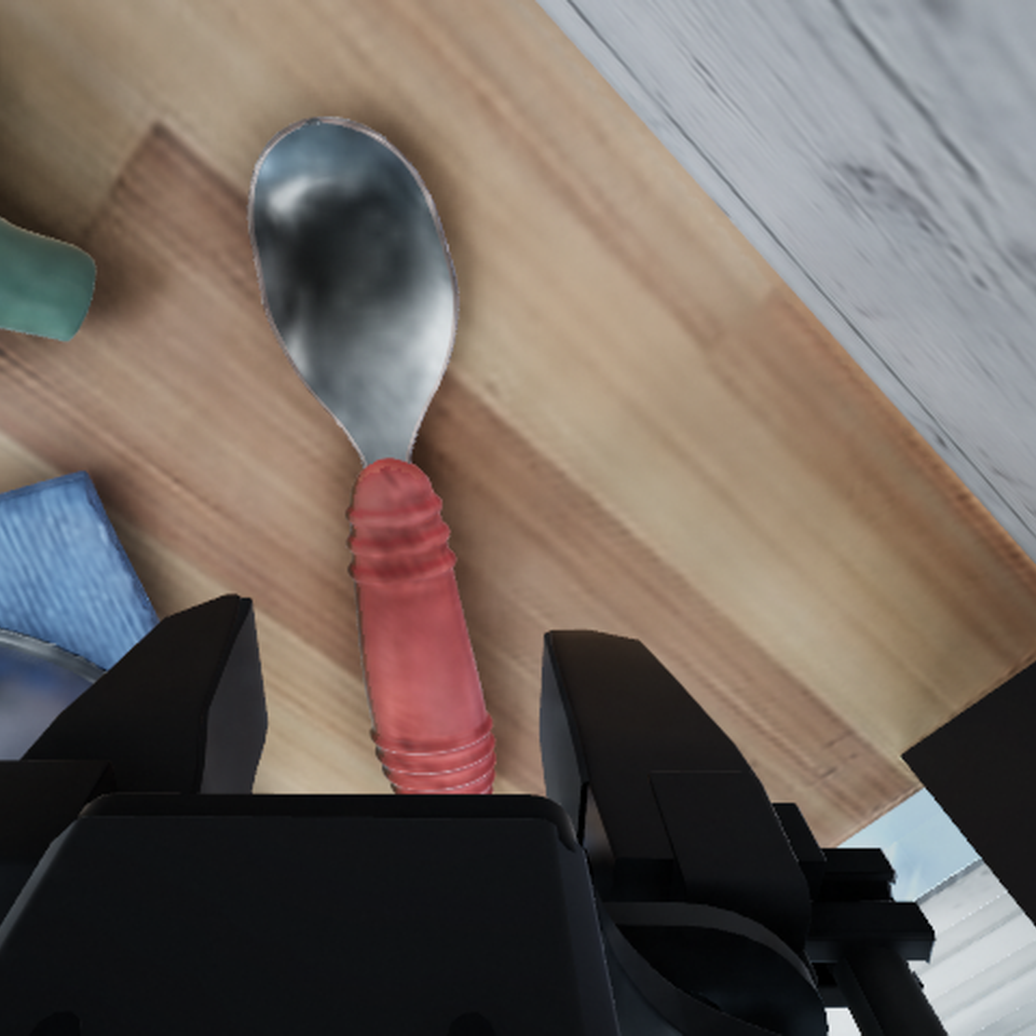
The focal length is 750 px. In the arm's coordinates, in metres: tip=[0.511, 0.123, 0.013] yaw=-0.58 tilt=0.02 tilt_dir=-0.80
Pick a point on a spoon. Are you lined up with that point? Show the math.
Spoon: at (348, 223)
Where the gripper would land: (407, 604)
Offset right in the image ≈ -0.008 m
Offset up in the image ≈ 0.061 m
Image right, in the arm's axes = (cos(yaw), sin(yaw)) = (cos(-0.58), sin(-0.58)) = (0.836, -0.548)
Image up, in the arm's axes = (-sin(yaw), cos(yaw)) = (0.548, 0.836)
Move = offset right · image right + offset up · image up = -0.008 · (0.836, -0.548) + 0.061 · (0.548, 0.836) = (0.027, 0.055) m
Goal = tip + move = (0.511, 0.123) + (0.027, 0.055) = (0.538, 0.178) m
Length of the move = √(0.027² + 0.055²) = 0.061 m
Lined up (within 0.02 m)? 0.061 ≥ 0.02, so no
